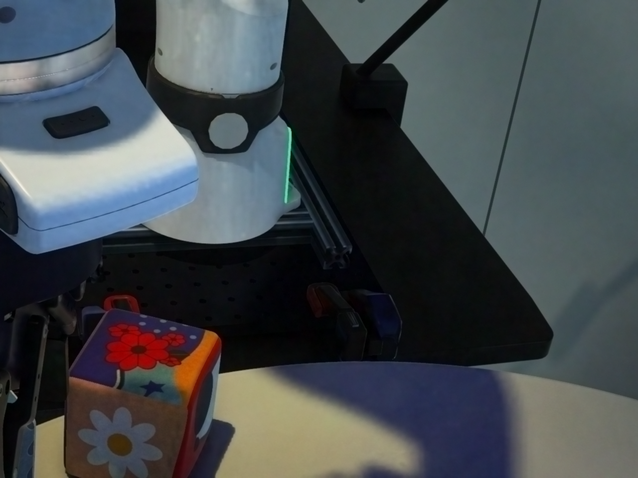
Prompt: Okay, the spot at pixel [245, 196] versus the colourful picture cube @ [134, 421]: which one's closer to the camera?
Response: colourful picture cube @ [134, 421]

Prompt: Please determine how far apart the spot at pixel [146, 15] and the colourful picture cube @ [134, 421] are. In centimeters, please. Leave out the unit.
Response: 91.4

Prompt: How far does the camera sit from the spot at pixel [485, 461] (centimeters)? Leave out the unit.
Response: 75.6

Prompt: For this image, determine the depth of the spot at pixel [197, 454]. In centimeters, please. Leave out the unit.
Response: 70.9

Prompt: Which one's further back, the spot at pixel [315, 355] or the spot at pixel [146, 15]?
Response: spot at pixel [146, 15]

